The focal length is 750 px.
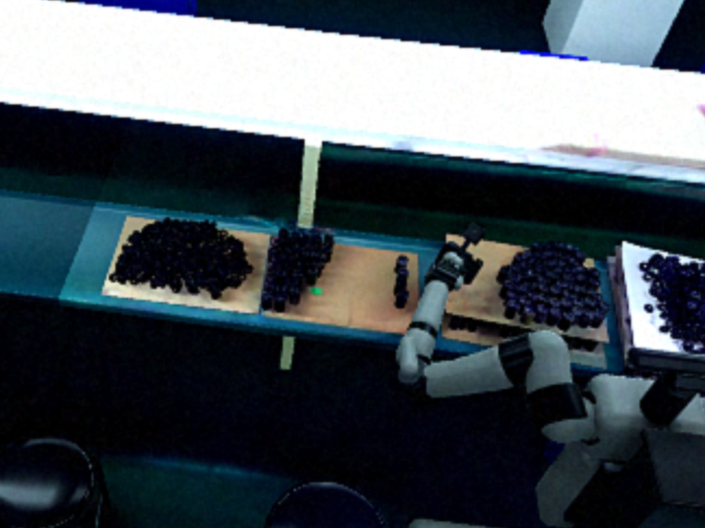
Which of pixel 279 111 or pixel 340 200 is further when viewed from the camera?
pixel 340 200

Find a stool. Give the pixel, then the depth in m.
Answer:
(31,468), 1.887 m

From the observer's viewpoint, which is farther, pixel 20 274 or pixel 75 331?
pixel 75 331

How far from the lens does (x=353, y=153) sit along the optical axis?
7.947 feet

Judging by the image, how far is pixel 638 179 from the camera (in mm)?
2525

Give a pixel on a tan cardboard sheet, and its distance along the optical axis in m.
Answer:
(347, 279), 2.058 m

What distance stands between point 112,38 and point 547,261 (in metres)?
1.360

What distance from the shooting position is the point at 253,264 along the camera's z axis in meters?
2.046

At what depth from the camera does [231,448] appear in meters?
2.480

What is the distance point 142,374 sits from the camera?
260.4 centimetres

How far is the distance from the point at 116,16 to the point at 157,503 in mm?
1483

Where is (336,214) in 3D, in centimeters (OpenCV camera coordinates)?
(-4.9, -14.9, 223.0)

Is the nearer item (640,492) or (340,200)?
(640,492)

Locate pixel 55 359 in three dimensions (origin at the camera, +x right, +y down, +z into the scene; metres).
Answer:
(-1.040, 0.336, 2.590)

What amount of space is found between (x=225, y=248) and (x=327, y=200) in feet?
1.232

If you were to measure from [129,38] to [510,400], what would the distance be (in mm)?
1777

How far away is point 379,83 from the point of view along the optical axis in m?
2.080

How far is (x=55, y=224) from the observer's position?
6.690ft

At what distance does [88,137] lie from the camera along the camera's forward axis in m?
2.300
